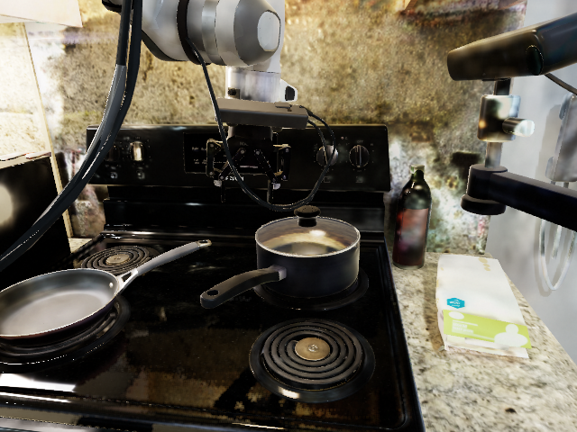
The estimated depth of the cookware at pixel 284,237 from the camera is 29 inches.
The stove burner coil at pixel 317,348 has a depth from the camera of 24 inches.
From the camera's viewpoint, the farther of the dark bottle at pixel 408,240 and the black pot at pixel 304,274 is the dark bottle.
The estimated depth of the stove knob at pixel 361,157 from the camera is 35 inches.
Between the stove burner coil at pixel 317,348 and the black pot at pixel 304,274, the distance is 6 inches.
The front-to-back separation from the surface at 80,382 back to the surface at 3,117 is 22 inches.
